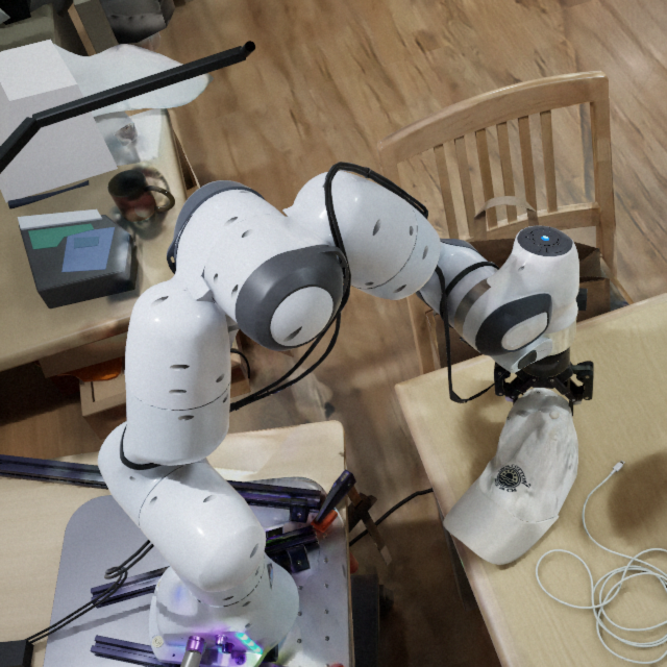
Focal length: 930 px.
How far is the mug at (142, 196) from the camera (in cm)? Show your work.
Actual size ≈ 12.8 cm
Opposite edges: (127, 170), (152, 214)
Apparent size = √((152 - 127)² + (214 - 170)²) = 51 px
Distance from the camera = focal length · actual size / apparent size = 930 · 12.8 / 51 = 233.4 cm
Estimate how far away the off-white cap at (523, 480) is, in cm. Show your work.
Actual size ≈ 26.1 cm
Opposite edges: (478, 555), (569, 406)
Apparent size = √((569 - 478)² + (555 - 406)²) = 175 px
Distance from the camera = focal length · actual size / apparent size = 930 · 26.1 / 175 = 138.7 cm
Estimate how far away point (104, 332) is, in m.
2.216
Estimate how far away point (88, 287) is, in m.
2.223
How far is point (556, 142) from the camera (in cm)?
293.1
